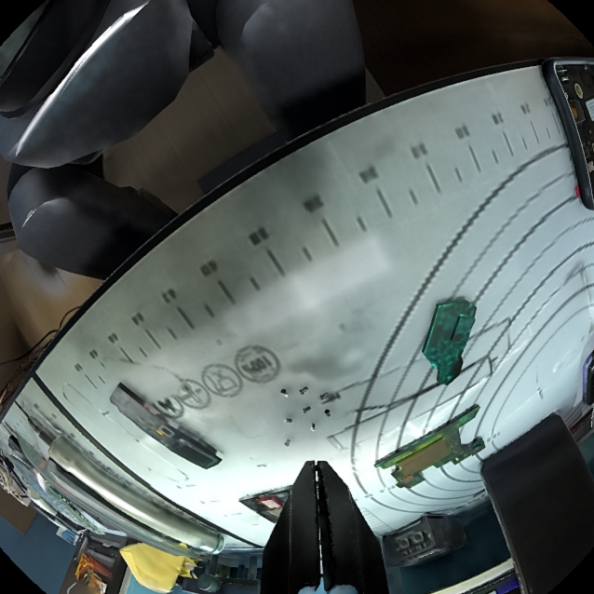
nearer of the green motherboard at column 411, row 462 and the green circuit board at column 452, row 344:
The green circuit board
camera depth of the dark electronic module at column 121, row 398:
10.6 cm
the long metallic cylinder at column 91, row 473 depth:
13.0 cm
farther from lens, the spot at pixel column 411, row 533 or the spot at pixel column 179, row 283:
The spot at pixel column 411, row 533
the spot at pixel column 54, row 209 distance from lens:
13.0 cm
